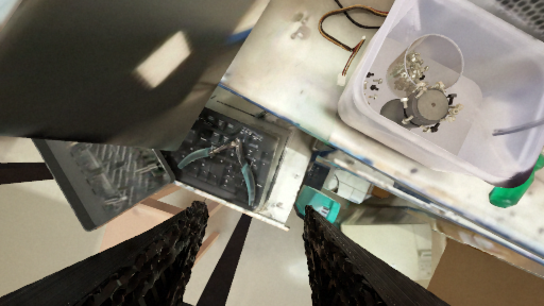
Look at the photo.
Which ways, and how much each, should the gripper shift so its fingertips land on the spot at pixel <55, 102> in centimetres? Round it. 11cm left, 6cm up and 2cm forward
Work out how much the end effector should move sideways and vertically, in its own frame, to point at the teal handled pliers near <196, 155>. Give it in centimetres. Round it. 12cm left and 5cm down
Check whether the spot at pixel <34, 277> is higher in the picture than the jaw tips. no
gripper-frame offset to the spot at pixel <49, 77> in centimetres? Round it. 10cm left, 7cm up and 2cm forward
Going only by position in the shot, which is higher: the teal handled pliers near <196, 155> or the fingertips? the teal handled pliers near <196, 155>
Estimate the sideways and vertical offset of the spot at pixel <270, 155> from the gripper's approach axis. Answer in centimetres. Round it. 1cm right and 5cm down
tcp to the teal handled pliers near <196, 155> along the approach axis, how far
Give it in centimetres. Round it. 18cm
